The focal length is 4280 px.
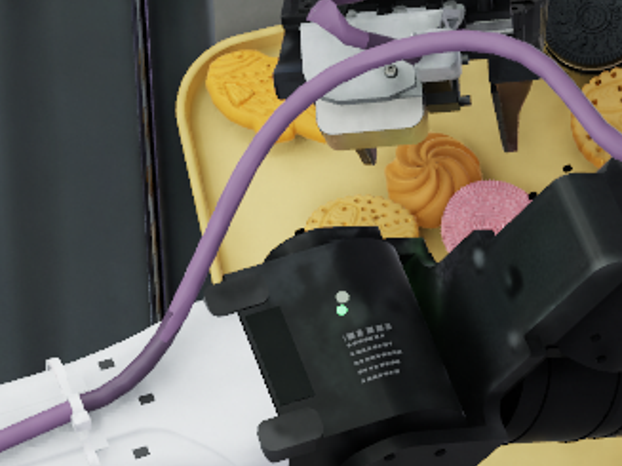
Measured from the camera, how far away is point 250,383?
138.8cm

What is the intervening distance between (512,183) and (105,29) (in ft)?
0.656

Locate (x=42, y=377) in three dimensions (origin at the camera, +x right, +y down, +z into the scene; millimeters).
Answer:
(-87, 47, 1387)

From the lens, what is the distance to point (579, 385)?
1.450 m

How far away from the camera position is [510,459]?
179.5cm

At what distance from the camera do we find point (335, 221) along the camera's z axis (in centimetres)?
182.7

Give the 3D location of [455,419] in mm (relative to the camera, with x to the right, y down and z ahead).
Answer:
(48, 61, 1407)

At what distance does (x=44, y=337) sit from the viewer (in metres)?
1.847

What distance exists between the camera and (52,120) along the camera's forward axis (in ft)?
6.198

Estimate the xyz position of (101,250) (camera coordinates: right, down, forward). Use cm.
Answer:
(-9.1, 0.7, 186.0)

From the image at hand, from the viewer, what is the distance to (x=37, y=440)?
137.4cm

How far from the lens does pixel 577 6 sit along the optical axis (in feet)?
6.113

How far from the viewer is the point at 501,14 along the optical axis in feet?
5.559

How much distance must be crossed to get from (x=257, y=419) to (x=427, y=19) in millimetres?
309

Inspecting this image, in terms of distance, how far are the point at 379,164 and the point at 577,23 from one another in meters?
0.105
